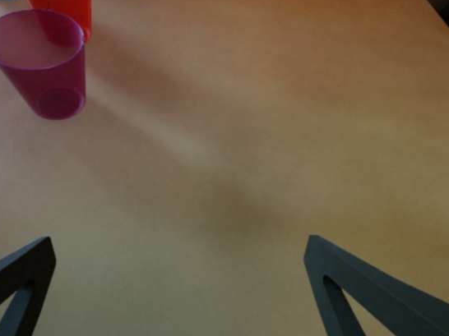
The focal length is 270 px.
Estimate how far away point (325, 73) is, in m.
0.41
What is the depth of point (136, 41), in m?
0.37
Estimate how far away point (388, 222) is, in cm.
29.8
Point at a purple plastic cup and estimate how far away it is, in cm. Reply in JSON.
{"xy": [28, 43], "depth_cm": 26.4}
